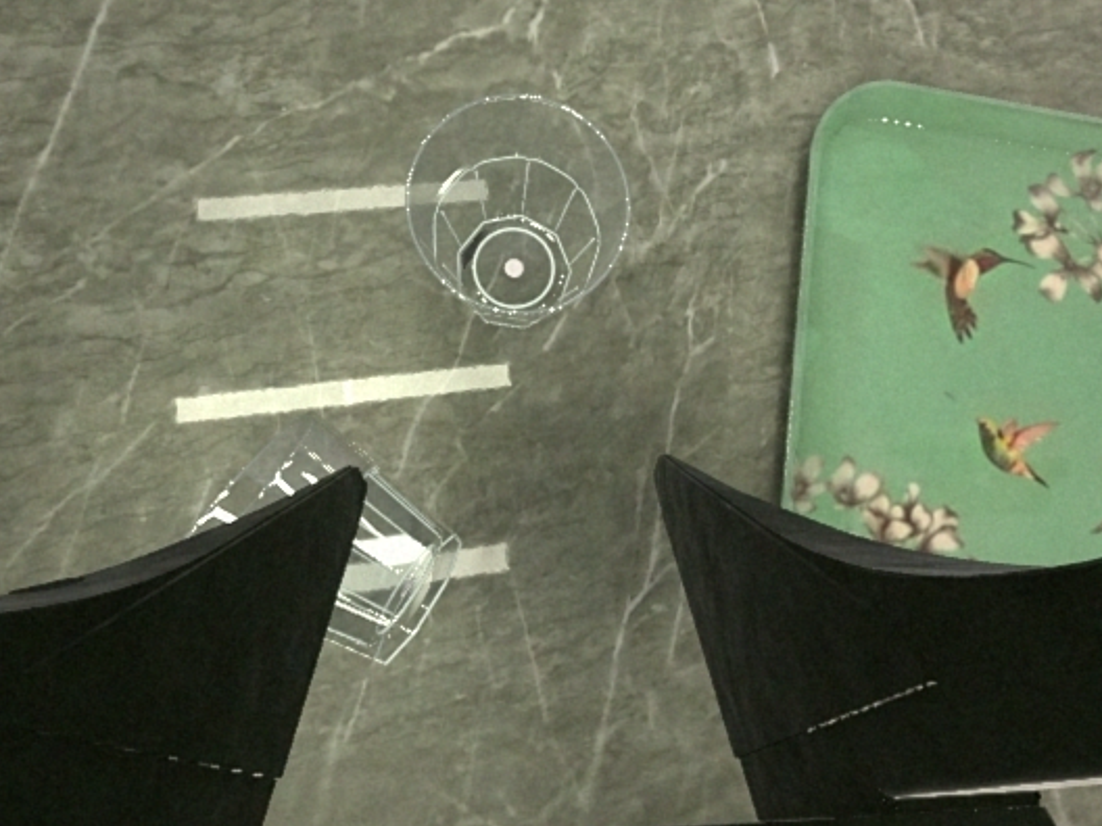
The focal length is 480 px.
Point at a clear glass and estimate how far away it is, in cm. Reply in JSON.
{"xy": [537, 230], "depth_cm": 25.9}
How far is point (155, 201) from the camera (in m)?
0.25
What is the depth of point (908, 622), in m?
0.05
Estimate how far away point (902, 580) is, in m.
0.05
